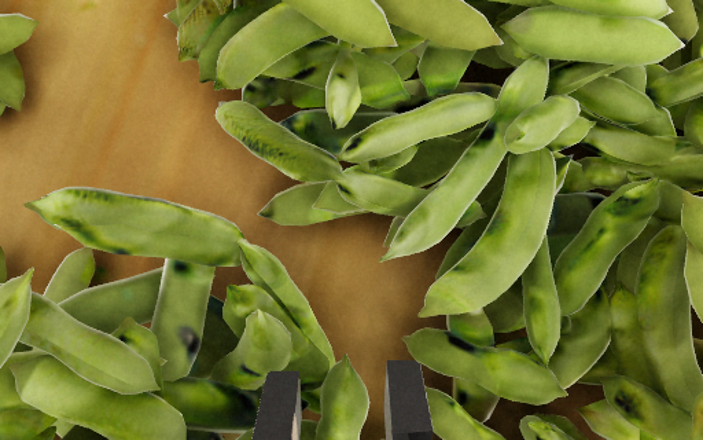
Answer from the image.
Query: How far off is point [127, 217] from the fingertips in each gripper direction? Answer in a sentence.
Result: Seen from the gripper's frame, the fingertips reach point [127, 217] by moving 2.0 inches to the left, 1.3 inches up and 0.9 inches forward.
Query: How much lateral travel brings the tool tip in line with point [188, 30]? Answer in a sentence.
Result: Measured left/right from the fingertips, point [188, 30] sits 1.8 inches to the left.
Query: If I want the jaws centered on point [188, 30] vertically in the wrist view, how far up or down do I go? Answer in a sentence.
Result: To bring the jaws onto point [188, 30] vertically in the wrist view, the gripper should travel 2.5 inches up.
